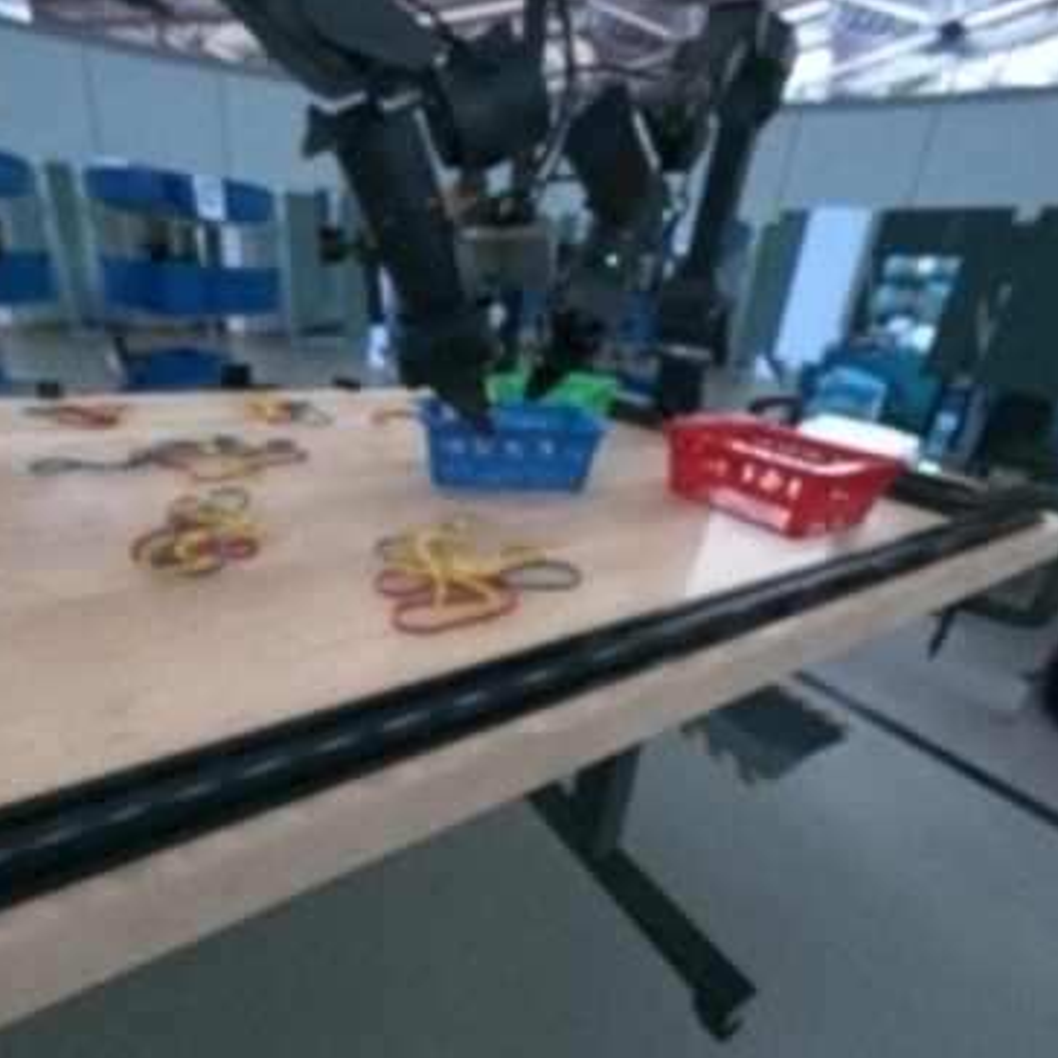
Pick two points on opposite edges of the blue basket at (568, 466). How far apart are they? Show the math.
Physical span ≈ 13.8 cm
Edge pixels: (424, 441), (595, 451)
Apparent span = sqrt((595 - 424)^2 + (451 - 441)^2) = 171 px
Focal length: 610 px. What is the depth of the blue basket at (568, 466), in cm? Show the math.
Depth = focal length * physical span / apparent span = 610 * 13.8 / 171 = 49.2 cm
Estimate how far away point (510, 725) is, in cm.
23.9
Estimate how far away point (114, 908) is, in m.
0.17
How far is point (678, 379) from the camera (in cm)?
74.4
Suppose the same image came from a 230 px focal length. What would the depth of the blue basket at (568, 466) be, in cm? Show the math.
Depth = focal length * physical span / apparent span = 230 * 13.8 / 171 = 18.6 cm
